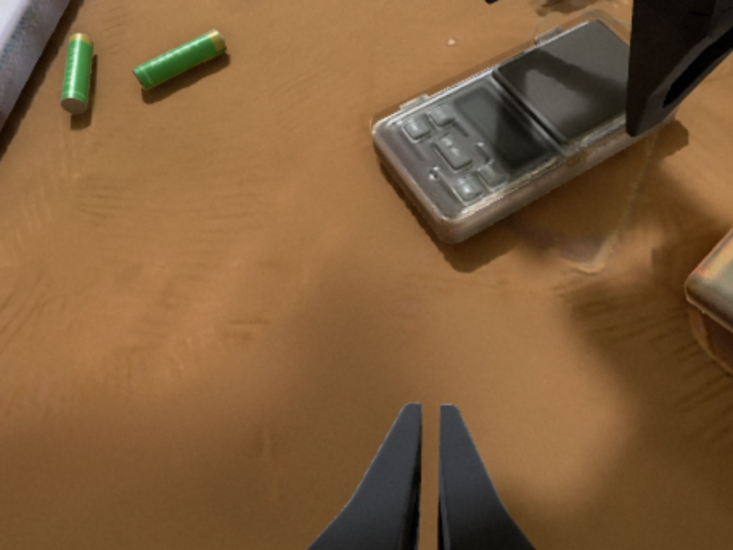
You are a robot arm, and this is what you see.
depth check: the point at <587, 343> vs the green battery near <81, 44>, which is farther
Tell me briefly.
The green battery near <81, 44> is the farther one.

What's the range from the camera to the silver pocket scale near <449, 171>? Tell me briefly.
It's about 21.7 centimetres away.

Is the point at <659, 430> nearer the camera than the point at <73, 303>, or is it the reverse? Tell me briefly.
The point at <659, 430> is closest.

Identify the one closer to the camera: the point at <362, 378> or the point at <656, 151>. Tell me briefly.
The point at <362, 378>, I think.

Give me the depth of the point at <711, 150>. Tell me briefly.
Estimated at 23.1 centimetres.

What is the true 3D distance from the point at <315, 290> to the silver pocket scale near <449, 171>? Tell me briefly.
~6.9 centimetres

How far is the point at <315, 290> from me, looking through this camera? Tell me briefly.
22.0 centimetres, roughly.

